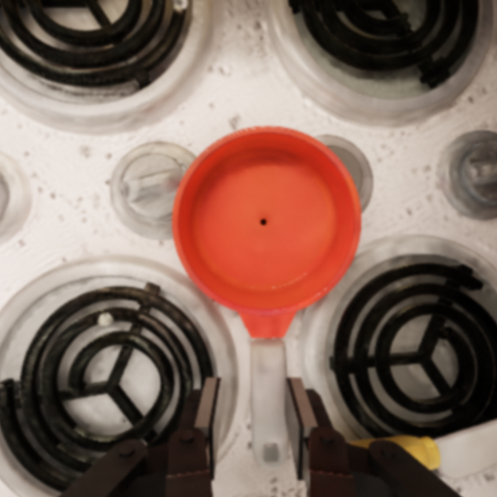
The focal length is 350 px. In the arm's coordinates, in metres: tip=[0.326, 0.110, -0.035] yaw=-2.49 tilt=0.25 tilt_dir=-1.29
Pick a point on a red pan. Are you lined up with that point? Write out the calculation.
Red pan: pixel (218, 217)
Where the gripper would land: (245, 378)
Error right in the image ≈ -0.015 m
Error up in the image ≈ 0.089 m
Image right, in the arm's axes = (cos(yaw), sin(yaw)) = (cos(-2.49), sin(-2.49)) = (-0.795, -0.606)
Image up, in the arm's axes = (-sin(yaw), cos(yaw)) = (0.606, -0.795)
Move = error right × image right + error up × image up = -0.015 × (-0.795, -0.606) + 0.089 × (0.606, -0.795) = (0.066, -0.062) m
New position = tip + move = (0.326, 0.110) + (0.066, -0.062) = (0.392, 0.048) m
Length of the move = √(0.066² + (-0.062)²) = 0.091 m
Lined up (within 0.02 m)? 0.091 ≥ 0.02, so no
